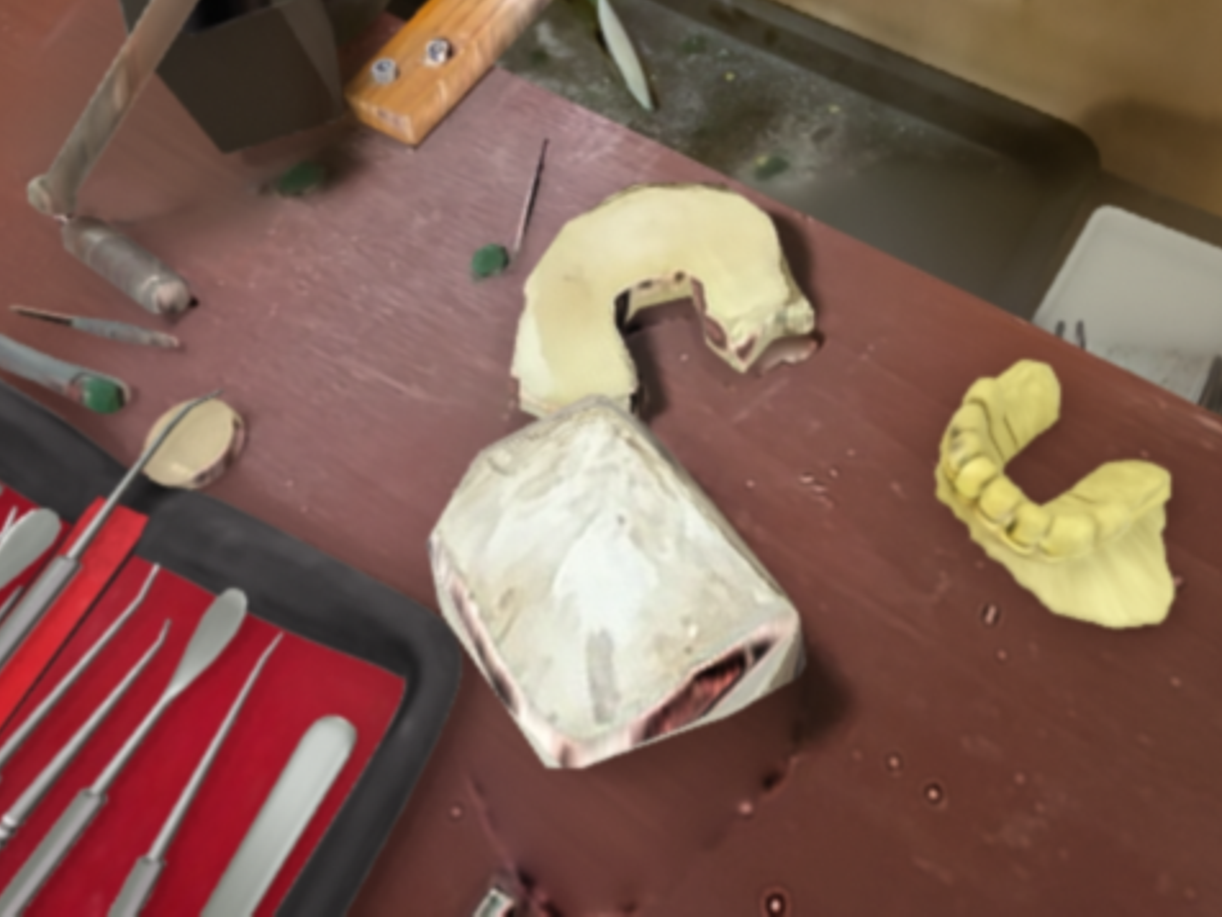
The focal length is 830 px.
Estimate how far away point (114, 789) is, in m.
0.163
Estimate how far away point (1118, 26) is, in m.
0.367
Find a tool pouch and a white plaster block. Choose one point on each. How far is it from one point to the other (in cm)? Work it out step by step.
Tool pouch: pixel (350, 653), depth ≈ 16.8 cm
White plaster block: pixel (609, 622), depth ≈ 13.6 cm
Gap in the image plane ≈ 5.8 cm
Depth gap = 16.8 - 13.6 = 3.2 cm
Distance = √(gap in the image plane² + depth gap²) = √(5.8² + 3.2²) = 6.6 cm
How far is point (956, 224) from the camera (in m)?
0.416
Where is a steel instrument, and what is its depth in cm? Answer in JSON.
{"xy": [50, 779], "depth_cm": 16.1}
